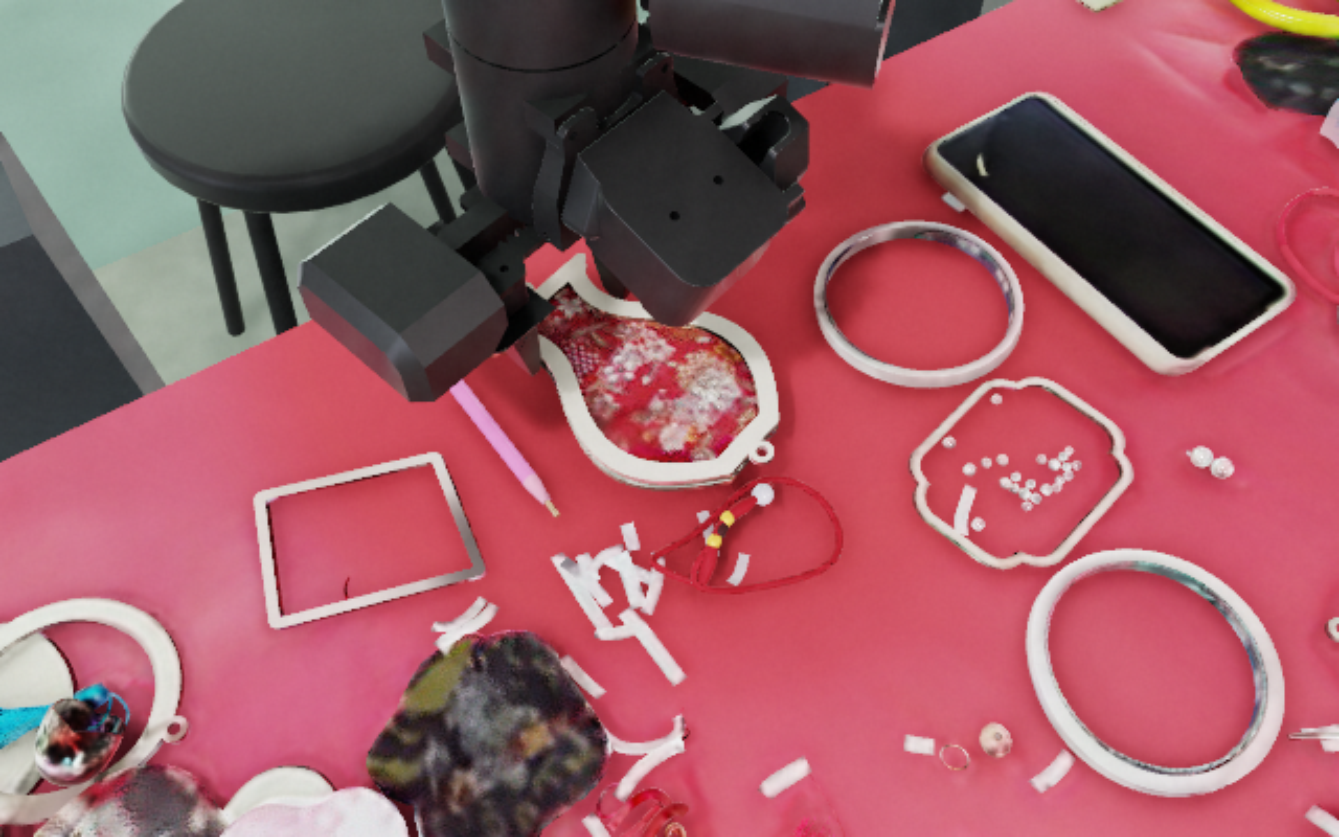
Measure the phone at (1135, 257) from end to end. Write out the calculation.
Actual size ≈ 16.0 cm
Endpoints: (965, 125), (1239, 338)
Size in pixels = √((1239 - 965)² + (338 - 125)²) = 347 px
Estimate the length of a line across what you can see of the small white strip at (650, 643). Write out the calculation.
Actual size ≈ 3.4 cm
Endpoints: (624, 611), (681, 681)
Size in pixels = √((681 - 624)² + (681 - 611)²) = 90 px
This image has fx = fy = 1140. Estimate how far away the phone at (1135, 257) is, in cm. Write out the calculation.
Depth = focal length · actual size / size in pixels = 1140 · 16.0 / 347 = 52.6 cm
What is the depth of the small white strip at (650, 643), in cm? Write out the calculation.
Depth = focal length · actual size / size in pixels = 1140 · 3.4 / 90 = 43.1 cm
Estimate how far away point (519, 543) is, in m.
0.441
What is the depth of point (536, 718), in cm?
40.0
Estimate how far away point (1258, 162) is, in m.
0.554
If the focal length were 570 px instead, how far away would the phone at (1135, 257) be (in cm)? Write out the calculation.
Depth = focal length · actual size / size in pixels = 570 · 16.0 / 347 = 26.3 cm
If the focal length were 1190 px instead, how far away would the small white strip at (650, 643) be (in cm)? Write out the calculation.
Depth = focal length · actual size / size in pixels = 1190 · 3.4 / 90 = 45.0 cm
